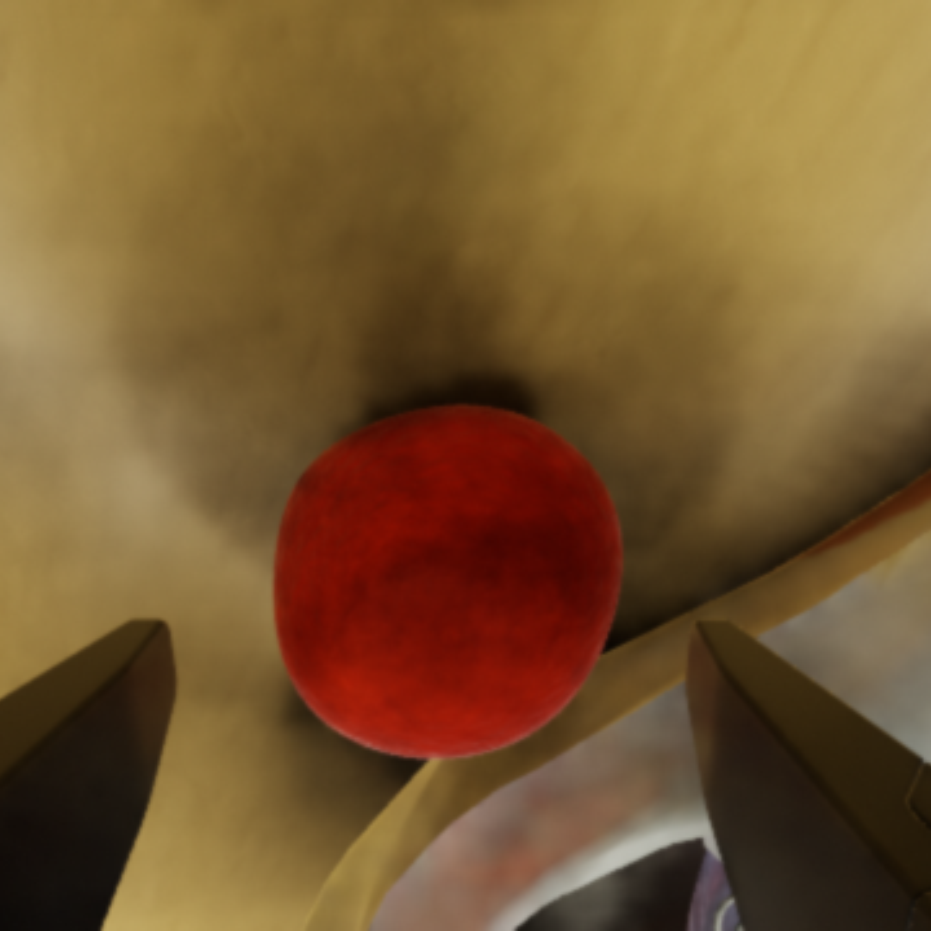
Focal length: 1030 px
**Question:** Current distance from fingertips to the spot at <451, 818>?
**Answer:** 2 in.

